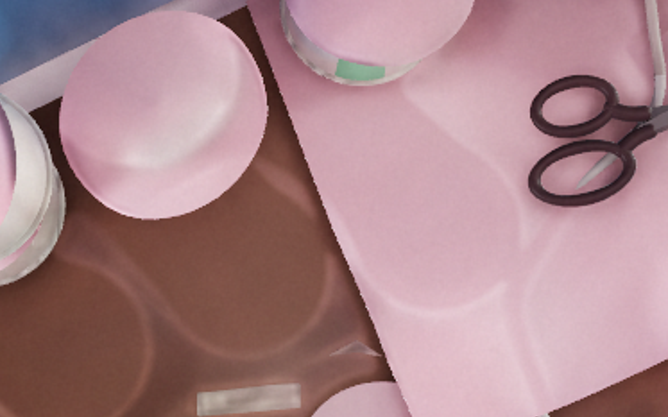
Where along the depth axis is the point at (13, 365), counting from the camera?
About 53.0 cm
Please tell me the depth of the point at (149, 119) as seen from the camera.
About 45.4 cm
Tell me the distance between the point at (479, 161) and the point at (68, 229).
About 18.4 cm
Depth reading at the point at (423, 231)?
About 53.2 cm
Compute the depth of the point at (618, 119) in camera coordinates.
About 53.0 cm
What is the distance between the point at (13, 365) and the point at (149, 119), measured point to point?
About 14.7 cm
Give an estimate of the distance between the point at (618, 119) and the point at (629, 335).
About 9.5 cm
